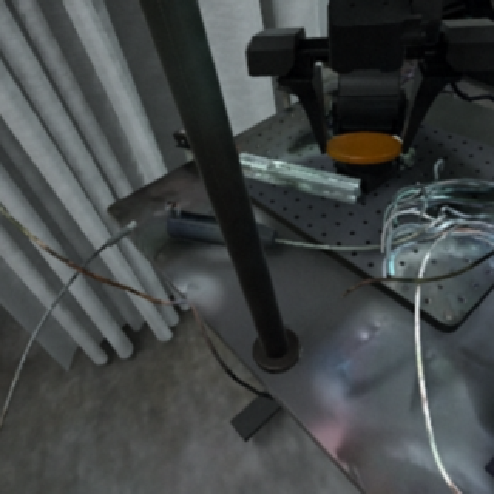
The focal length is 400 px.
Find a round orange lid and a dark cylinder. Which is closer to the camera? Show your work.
Round orange lid: pixel (366, 153), depth ≈ 34.8 cm
Dark cylinder: pixel (195, 226), depth ≈ 52.2 cm
Compare the depths: 34.8 < 52.2
Closer to the camera: round orange lid
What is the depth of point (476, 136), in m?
0.643
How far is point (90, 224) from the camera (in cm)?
102.0
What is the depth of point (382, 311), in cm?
44.3
